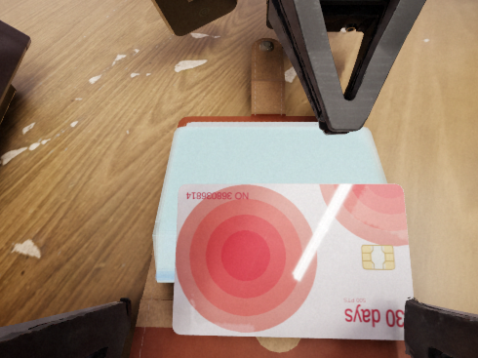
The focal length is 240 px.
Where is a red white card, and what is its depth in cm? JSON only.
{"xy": [339, 266], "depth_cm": 8.8}
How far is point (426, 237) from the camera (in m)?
0.11
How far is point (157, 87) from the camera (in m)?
0.16
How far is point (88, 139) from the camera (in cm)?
13.8
